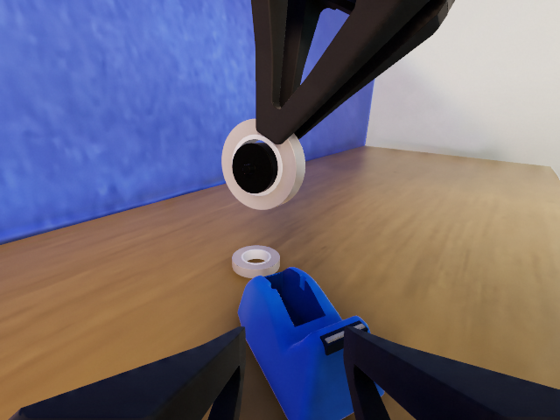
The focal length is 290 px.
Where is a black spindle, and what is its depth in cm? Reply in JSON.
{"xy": [255, 174], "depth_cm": 14.0}
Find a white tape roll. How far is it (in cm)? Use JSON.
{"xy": [256, 269], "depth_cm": 27.0}
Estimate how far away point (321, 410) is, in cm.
14.6
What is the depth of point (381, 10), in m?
0.08
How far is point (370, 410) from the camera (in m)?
0.09
